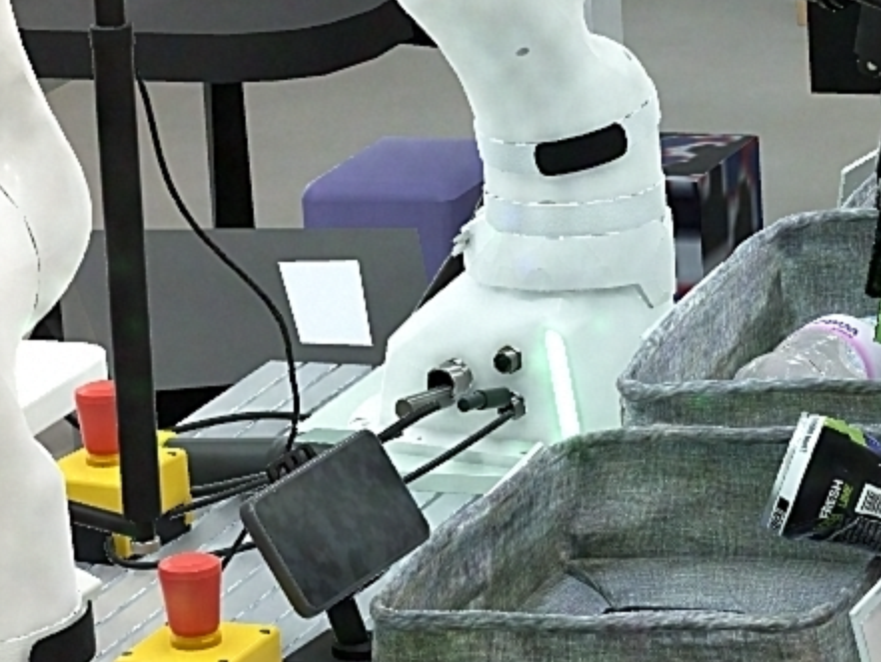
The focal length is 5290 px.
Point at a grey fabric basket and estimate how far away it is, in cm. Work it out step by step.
Pixel: (640, 651)
Endpoints: (369, 612), (850, 621)
Apparent span = sqrt((850 - 369)^2 + (621 - 612)^2) = 481 px
Actual span ≈ 21.6 cm
Distance from the camera = focal length * actual span / apparent span = 5290 * 21.6 / 481 = 237.6 cm
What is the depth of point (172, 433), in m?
3.309
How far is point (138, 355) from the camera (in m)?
2.944
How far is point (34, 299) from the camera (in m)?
2.502
